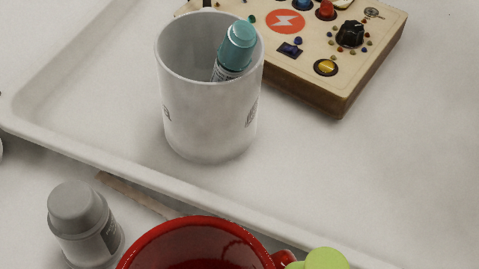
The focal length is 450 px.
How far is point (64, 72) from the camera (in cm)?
42.4
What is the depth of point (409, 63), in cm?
46.4
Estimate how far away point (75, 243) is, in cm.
28.9
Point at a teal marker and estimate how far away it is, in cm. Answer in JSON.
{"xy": [239, 52], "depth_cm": 28.5}
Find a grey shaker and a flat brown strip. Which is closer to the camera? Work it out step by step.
Grey shaker: at (72, 222), depth: about 27.4 cm
Flat brown strip: at (111, 181), depth: about 36.6 cm
Compare the depths: 27.4 < 36.6
Closer: grey shaker
